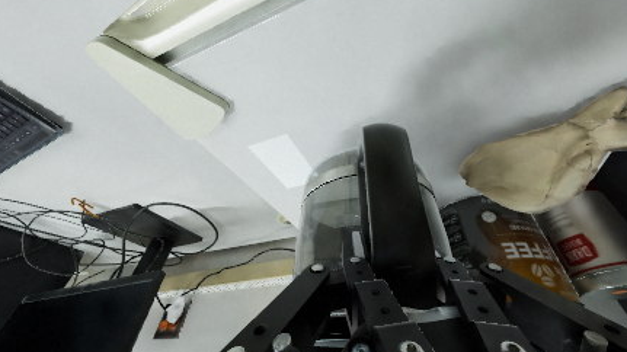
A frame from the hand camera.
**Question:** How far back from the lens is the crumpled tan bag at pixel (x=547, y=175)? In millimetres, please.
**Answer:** About 243 mm.

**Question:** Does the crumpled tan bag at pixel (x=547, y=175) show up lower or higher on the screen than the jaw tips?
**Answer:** Higher.

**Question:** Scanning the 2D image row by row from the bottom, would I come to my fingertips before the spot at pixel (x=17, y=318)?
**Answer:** No.

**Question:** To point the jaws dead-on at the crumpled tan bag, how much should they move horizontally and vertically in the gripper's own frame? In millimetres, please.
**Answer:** 187 mm right / 33 mm up.

